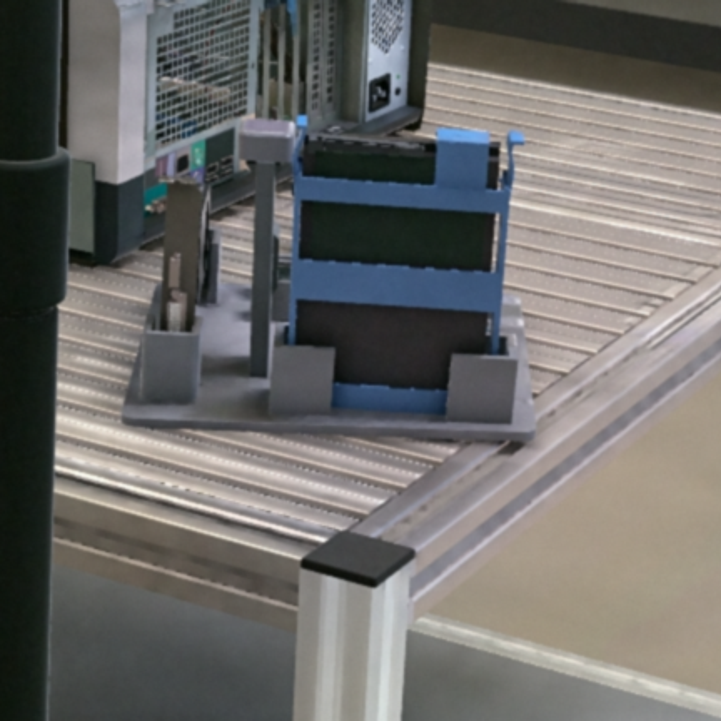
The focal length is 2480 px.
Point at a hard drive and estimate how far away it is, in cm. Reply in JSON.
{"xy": [396, 306], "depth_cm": 129.6}
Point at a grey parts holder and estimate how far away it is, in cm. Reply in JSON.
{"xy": [234, 346], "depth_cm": 139.9}
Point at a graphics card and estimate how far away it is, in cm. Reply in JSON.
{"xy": [179, 211], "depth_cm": 129.9}
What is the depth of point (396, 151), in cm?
126.1
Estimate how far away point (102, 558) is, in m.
1.214
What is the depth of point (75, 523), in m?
1.231
